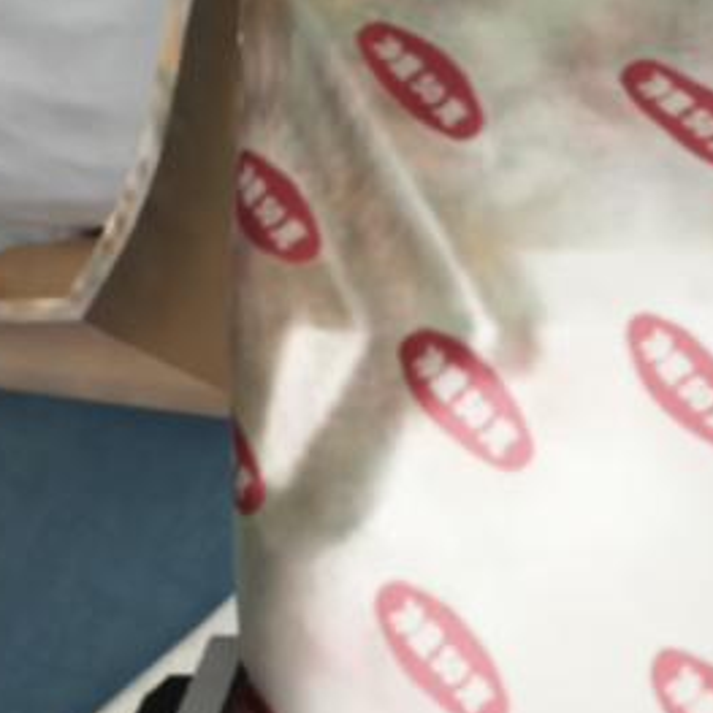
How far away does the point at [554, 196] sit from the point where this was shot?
0.155 m
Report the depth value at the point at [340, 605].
0.146 m
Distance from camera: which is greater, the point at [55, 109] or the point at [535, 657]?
The point at [55, 109]
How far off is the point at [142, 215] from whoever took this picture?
0.237 m
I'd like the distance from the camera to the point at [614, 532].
0.142 m
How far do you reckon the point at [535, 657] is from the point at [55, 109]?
0.227 m
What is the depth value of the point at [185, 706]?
0.146 m
